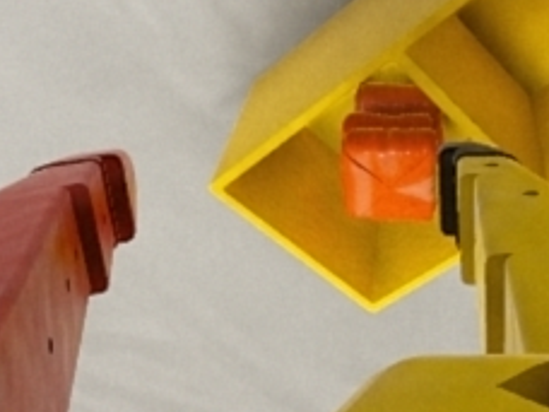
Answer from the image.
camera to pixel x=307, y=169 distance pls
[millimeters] 168 mm.
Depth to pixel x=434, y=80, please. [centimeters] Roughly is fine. 12 cm.
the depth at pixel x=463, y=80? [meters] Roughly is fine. 0.13 m.
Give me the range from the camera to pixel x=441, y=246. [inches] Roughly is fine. 6 in.
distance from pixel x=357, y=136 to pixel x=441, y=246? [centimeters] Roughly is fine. 3 cm.
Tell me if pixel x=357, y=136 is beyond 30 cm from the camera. No.
